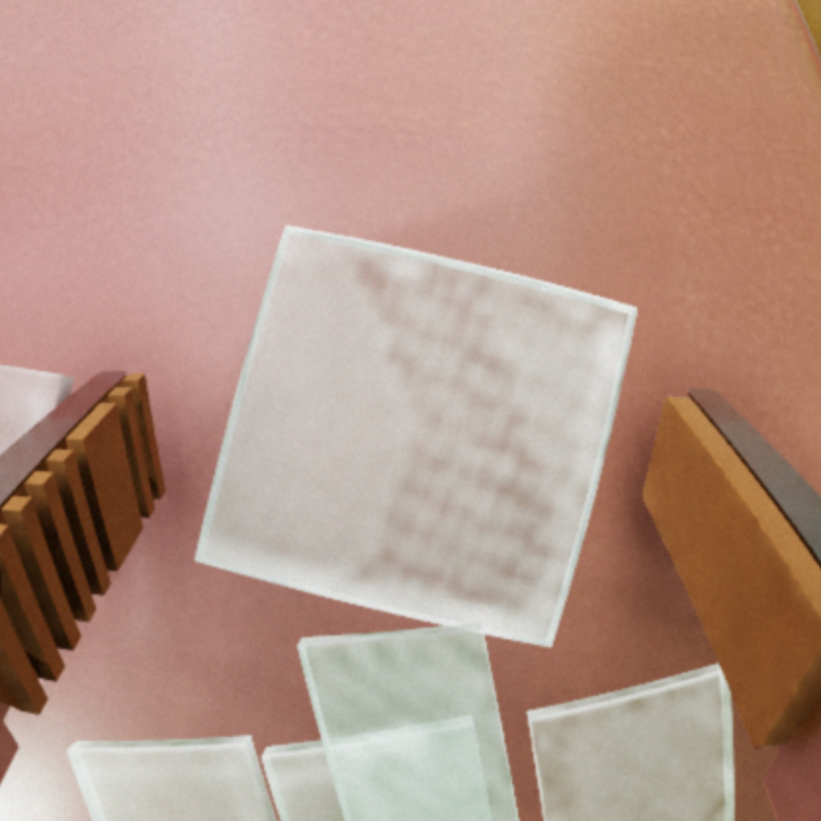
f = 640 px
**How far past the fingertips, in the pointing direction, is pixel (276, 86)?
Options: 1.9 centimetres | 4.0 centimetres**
4.0 centimetres

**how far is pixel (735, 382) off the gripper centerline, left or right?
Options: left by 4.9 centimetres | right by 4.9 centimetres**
right by 4.9 centimetres

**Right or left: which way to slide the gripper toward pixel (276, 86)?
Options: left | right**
left

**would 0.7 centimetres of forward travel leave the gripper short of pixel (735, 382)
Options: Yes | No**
Yes

